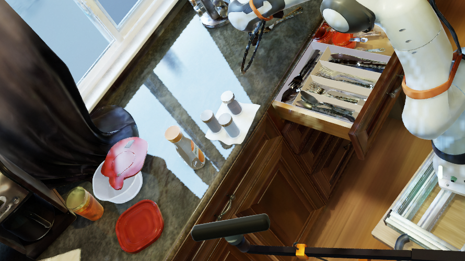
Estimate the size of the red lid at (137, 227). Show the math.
Real size ≈ 15.8 cm
Endpoints: (118, 240), (160, 212)
Apparent size = sqrt((160 - 118)^2 + (240 - 212)^2) = 50 px
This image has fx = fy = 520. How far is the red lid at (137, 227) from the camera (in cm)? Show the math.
Depth = focal length * real size / apparent size = 520 * 15.8 / 50 = 164.3 cm
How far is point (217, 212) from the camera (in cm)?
168.2
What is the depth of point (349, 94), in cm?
176.1
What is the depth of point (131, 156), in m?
1.68
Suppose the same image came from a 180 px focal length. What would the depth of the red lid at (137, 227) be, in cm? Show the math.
Depth = focal length * real size / apparent size = 180 * 15.8 / 50 = 56.9 cm
